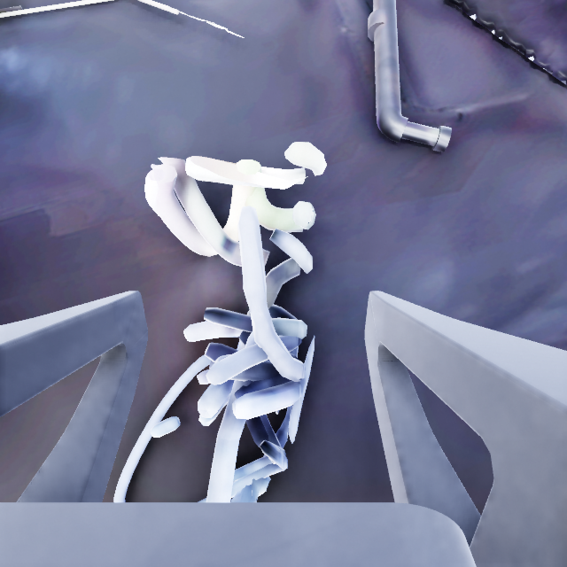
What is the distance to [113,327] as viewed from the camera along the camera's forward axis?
8.8cm

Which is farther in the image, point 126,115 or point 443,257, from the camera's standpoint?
point 126,115

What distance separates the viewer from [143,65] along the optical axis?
231 millimetres

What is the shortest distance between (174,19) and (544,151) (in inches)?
8.50

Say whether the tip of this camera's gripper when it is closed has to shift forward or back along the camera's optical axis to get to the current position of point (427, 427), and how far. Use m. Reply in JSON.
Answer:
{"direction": "back", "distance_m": 0.022}

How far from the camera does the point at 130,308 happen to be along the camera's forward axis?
98 mm

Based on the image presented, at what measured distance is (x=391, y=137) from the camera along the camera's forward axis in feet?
0.686

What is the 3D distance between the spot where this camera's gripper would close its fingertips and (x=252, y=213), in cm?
4.5

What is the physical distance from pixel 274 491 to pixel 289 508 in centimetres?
15.7

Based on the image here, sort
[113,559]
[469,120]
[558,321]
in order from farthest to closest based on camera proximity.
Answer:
[469,120]
[558,321]
[113,559]

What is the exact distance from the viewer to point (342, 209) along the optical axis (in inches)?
8.05

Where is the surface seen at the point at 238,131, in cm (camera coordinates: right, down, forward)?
(-2.3, -7.9, 21.8)

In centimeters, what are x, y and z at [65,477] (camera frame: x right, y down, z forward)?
(-4.1, 3.7, 7.9)

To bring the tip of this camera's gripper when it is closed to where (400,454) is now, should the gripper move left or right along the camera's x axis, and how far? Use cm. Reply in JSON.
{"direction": "right", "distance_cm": 3.0}

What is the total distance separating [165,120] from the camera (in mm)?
220

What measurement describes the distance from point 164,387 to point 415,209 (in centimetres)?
14.3

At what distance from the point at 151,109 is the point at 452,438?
216mm

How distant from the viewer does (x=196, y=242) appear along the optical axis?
185 mm

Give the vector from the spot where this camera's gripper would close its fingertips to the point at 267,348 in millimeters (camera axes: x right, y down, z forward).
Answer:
(2, 14, 30)

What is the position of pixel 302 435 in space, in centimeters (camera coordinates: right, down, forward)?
(0.8, 6.3, 17.3)

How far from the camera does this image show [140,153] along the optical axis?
8.43 inches

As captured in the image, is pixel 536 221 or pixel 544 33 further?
pixel 544 33

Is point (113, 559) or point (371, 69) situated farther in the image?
point (371, 69)

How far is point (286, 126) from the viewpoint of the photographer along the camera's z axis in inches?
8.62

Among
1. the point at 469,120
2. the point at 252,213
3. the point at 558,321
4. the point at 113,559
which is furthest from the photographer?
the point at 469,120

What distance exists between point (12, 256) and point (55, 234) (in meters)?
0.021

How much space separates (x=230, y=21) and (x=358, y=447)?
0.776 feet
